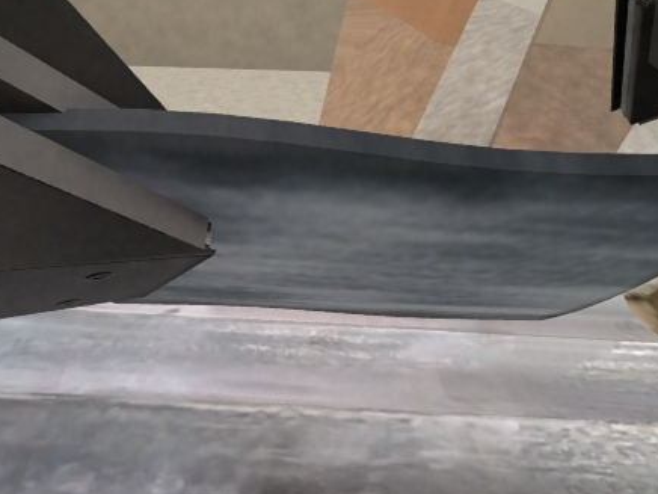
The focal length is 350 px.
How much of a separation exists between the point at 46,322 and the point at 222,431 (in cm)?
14.1

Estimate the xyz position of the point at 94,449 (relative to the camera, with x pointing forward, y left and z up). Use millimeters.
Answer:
(160, 124, -106)

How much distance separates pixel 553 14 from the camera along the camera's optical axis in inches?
30.86

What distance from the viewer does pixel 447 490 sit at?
0.184 m

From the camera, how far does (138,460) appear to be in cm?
16.1

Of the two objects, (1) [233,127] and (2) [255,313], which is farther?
(2) [255,313]

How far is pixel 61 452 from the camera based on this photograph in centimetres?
15.5

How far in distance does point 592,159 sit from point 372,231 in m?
0.032

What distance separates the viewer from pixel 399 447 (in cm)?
19.4

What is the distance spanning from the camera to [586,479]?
20.5cm

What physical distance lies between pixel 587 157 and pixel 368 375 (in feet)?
0.641

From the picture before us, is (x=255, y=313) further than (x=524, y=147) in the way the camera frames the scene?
No

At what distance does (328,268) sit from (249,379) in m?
0.164

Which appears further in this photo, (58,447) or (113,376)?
(113,376)

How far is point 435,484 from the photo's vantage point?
18.5 centimetres

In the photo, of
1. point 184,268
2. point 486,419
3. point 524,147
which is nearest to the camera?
point 184,268

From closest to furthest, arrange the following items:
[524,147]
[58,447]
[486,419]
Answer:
1. [58,447]
2. [486,419]
3. [524,147]

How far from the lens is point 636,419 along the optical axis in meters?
0.233

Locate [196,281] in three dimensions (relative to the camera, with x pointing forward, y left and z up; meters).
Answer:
(0.075, 0.031, -0.008)

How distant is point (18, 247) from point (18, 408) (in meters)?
0.206

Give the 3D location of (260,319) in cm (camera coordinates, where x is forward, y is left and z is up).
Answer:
(23.6, 5.2, -5.1)

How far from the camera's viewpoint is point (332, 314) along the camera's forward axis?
0.258 meters

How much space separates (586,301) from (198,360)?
0.643 ft
